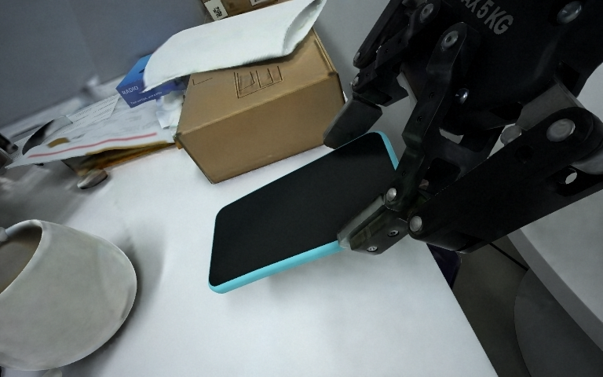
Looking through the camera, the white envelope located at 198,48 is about 44.6 cm away.
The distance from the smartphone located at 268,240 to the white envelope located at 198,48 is 36.8 cm.
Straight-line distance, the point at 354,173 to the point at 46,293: 23.7 cm.
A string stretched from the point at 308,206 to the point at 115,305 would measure 19.9 cm.
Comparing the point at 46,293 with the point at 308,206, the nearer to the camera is the point at 308,206.
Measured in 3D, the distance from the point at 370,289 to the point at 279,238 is 9.4 cm.
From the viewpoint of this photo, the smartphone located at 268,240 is 19.4 cm away.
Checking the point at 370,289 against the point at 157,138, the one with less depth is the point at 370,289.
